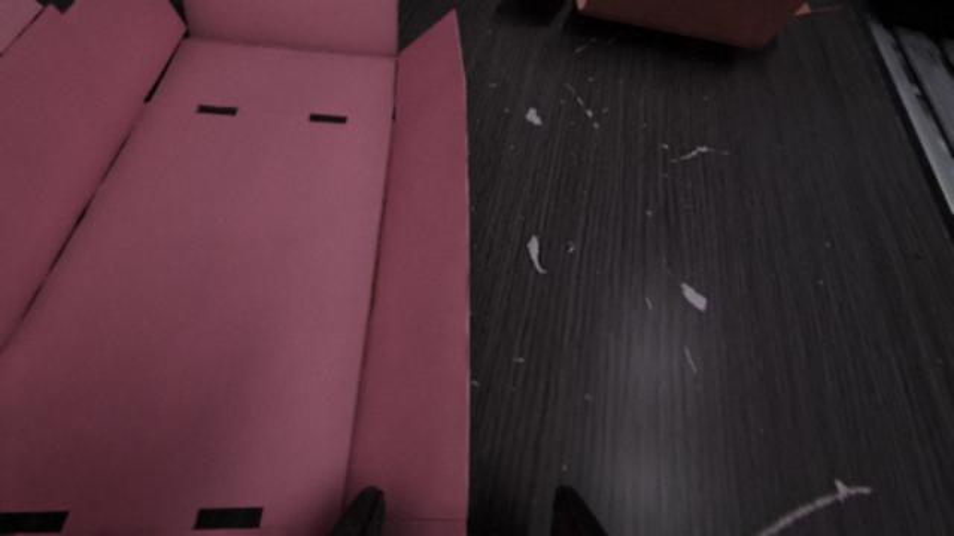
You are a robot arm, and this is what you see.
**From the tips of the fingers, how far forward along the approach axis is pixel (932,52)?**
22.6 centimeters

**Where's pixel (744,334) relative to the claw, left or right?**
Right

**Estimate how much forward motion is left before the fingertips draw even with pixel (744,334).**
5.9 centimeters

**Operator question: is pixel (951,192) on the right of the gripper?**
Yes

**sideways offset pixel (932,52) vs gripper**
Right by 29.4 centimeters

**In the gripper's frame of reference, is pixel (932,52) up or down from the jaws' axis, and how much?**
Up by 11.7 centimeters

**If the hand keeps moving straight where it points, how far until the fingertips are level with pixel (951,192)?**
12.7 centimeters

